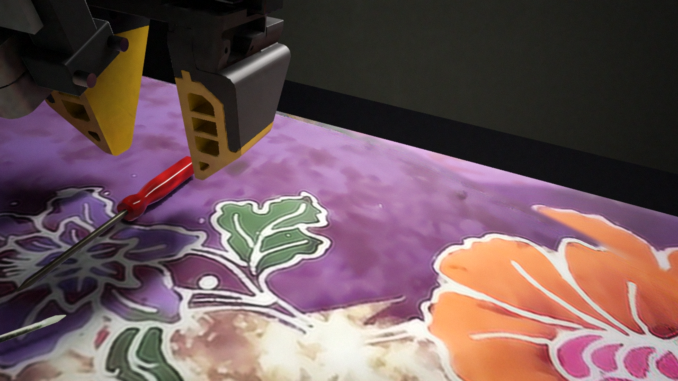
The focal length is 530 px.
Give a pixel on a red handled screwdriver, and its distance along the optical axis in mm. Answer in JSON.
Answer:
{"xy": [149, 190], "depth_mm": 248}

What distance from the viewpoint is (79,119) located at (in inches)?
9.50

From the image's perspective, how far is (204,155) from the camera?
0.232m

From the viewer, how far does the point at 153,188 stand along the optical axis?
0.819 feet

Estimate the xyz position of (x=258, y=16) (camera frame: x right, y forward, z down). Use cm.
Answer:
(-3.2, 21.2, -7.0)

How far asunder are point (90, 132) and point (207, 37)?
0.098 meters

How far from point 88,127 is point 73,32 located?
0.364 feet

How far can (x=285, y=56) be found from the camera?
0.241 metres

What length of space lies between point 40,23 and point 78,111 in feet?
0.383

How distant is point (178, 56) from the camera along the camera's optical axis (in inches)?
7.61

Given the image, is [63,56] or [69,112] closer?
[63,56]

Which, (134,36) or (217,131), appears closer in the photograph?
(217,131)

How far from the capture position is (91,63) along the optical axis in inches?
5.97

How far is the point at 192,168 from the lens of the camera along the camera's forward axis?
0.911 ft

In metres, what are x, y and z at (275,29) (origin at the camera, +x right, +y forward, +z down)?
(-0.028, 0.232, -0.071)

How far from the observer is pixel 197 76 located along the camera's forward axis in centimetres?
19.8

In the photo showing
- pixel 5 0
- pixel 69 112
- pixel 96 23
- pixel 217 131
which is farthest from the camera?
pixel 69 112
